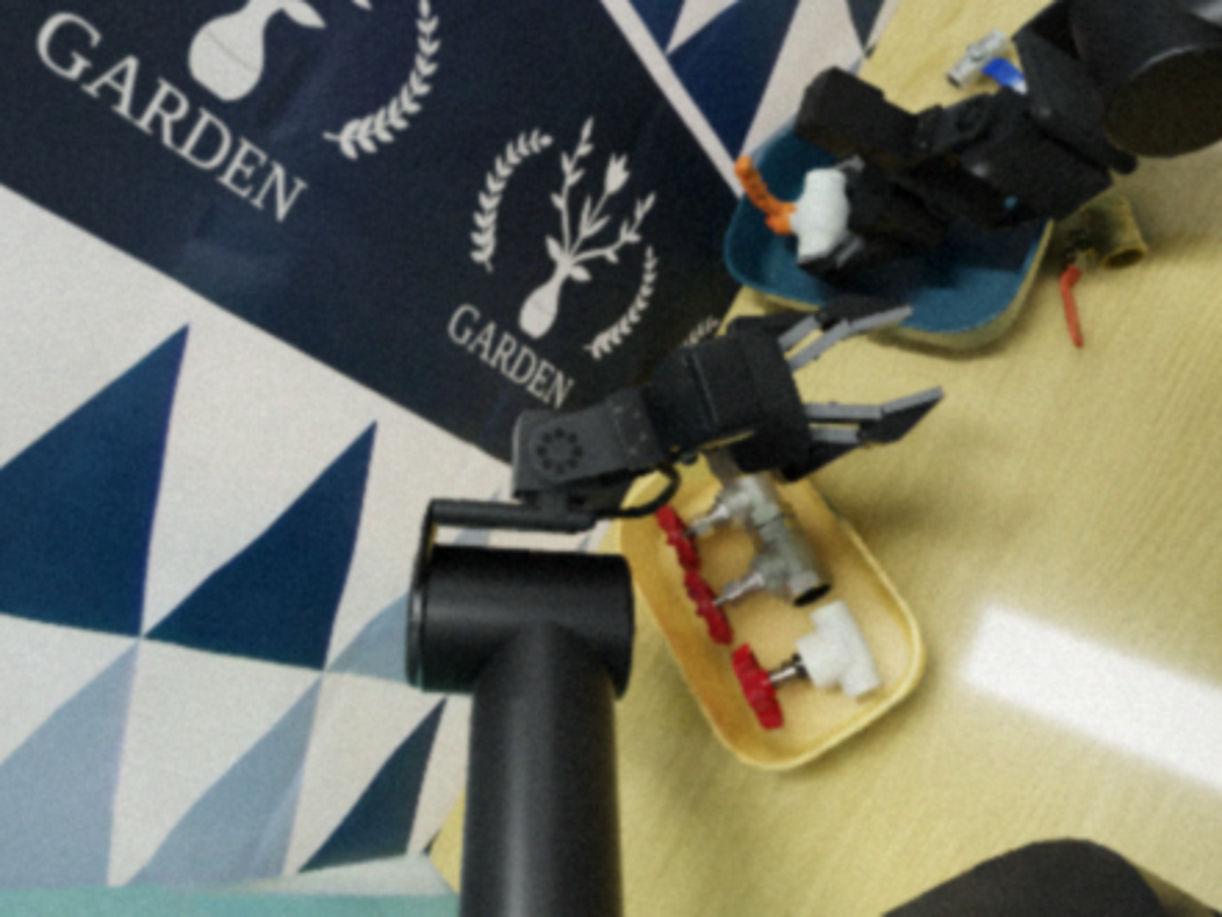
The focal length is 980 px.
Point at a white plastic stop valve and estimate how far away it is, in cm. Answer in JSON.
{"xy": [849, 649], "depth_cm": 70.0}
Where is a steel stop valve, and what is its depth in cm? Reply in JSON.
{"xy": [763, 500], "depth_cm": 77.1}
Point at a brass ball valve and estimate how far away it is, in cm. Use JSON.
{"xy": [1101, 223], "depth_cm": 71.7}
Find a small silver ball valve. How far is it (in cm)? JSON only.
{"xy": [968, 76], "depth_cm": 83.1}
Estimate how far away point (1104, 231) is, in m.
0.71
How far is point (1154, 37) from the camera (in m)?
0.53
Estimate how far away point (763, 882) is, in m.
0.71
